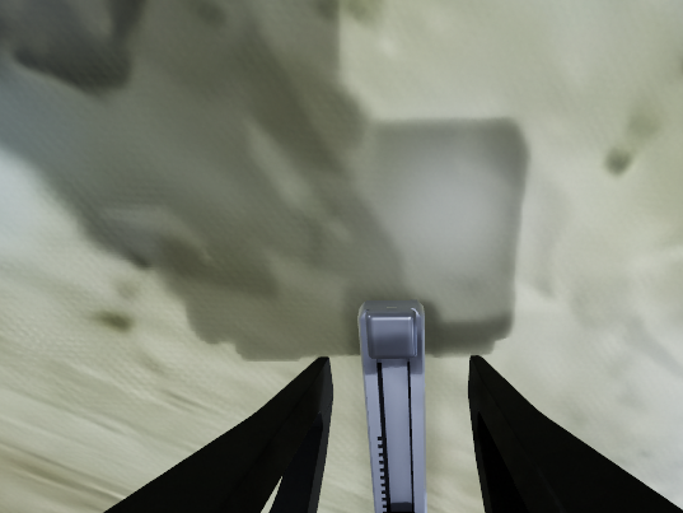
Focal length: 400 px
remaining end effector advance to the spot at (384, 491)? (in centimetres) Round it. 1 cm
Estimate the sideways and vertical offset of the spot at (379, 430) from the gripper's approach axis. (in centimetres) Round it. left: 1 cm, down: 4 cm
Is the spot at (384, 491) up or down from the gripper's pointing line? down
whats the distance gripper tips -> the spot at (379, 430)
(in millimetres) 41 mm
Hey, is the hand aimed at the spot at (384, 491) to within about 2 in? no
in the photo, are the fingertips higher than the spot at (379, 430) yes
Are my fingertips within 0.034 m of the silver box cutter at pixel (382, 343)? yes
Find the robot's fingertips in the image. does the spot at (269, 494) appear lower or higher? lower
